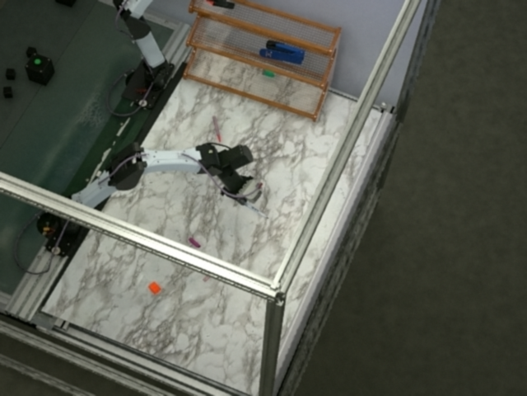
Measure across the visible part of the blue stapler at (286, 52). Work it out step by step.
Physical size ≈ 13.2 cm
Edge pixels: (266, 48), (305, 56)
Apparent size = sqrt((305 - 266)^2 + (56 - 48)^2) = 40 px
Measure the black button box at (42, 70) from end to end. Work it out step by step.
Physical size ≈ 10.0 cm
Edge pixels: (26, 64), (53, 74)
Apparent size = sqrt((53 - 26)^2 + (74 - 64)^2) = 29 px
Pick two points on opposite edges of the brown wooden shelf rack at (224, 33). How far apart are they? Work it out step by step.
Physical size ≈ 50.7 cm
Edge pixels: (188, 35), (332, 76)
Apparent size = sqrt((332 - 188)^2 + (76 - 35)^2) = 150 px
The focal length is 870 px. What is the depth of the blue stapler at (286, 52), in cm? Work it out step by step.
Depth = focal length * physical size / apparent size = 870 * 13.2 / 40 = 287.1 cm
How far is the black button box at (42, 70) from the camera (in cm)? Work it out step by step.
Depth = focal length * physical size / apparent size = 870 * 10.0 / 29 = 300.0 cm
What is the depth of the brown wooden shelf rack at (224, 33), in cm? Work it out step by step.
Depth = focal length * physical size / apparent size = 870 * 50.7 / 150 = 294.1 cm
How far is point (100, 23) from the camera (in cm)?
316.2
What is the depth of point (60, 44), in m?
3.107
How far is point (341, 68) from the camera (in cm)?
301.1
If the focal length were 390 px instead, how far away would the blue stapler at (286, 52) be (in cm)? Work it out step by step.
Depth = focal length * physical size / apparent size = 390 * 13.2 / 40 = 128.7 cm
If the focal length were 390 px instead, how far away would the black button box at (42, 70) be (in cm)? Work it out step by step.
Depth = focal length * physical size / apparent size = 390 * 10.0 / 29 = 134.5 cm
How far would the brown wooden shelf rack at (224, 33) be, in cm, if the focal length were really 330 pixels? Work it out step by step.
Depth = focal length * physical size / apparent size = 330 * 50.7 / 150 = 111.5 cm
